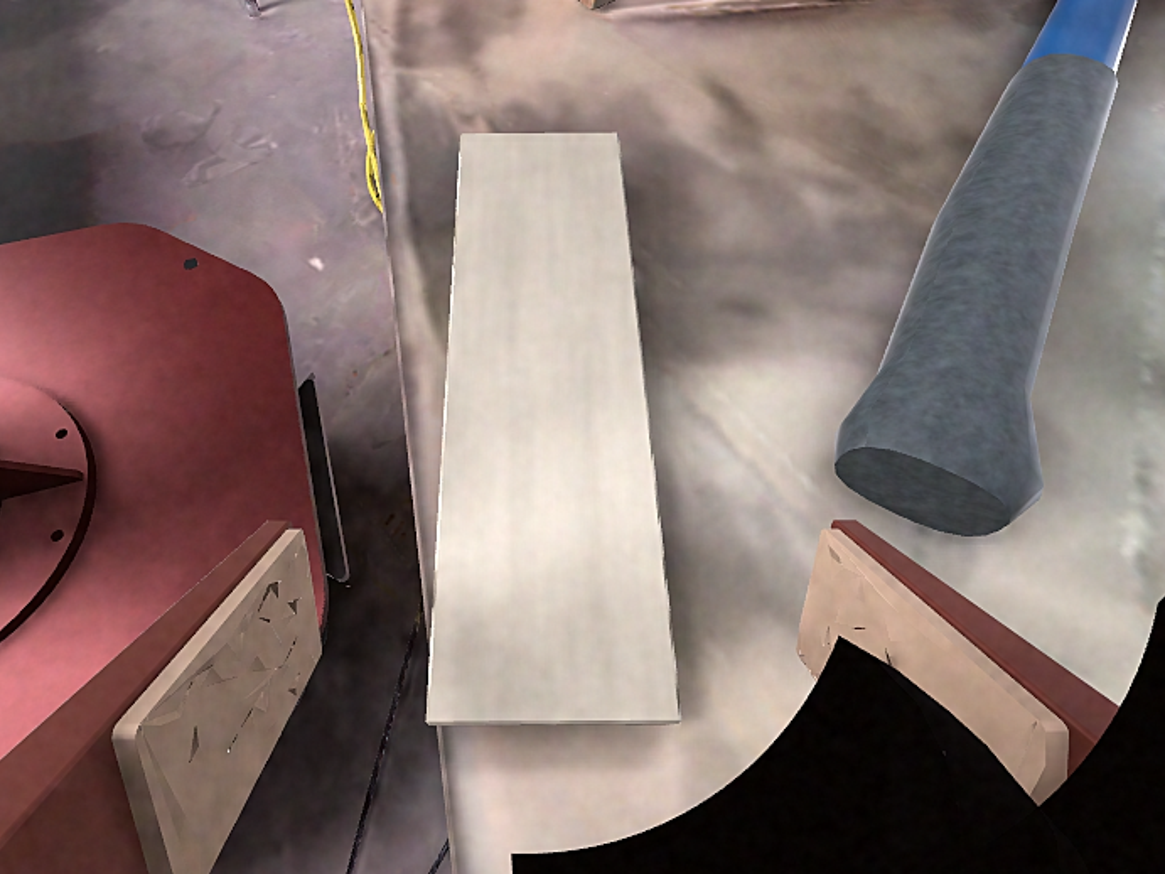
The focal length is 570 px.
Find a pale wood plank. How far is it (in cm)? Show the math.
Position in the image: (563, 463)
Edge pixels: (443, 429), (650, 429)
Apparent size = 650 - 443 = 207 px
True size: about 4.5 cm
Distance from the camera = focal length * true size / apparent size = 570 * 4.5 / 207 = 12.4 cm
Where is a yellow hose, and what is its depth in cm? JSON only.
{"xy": [361, 66], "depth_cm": 84.7}
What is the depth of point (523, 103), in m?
0.186
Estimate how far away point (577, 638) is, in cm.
10.5
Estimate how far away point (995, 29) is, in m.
0.201
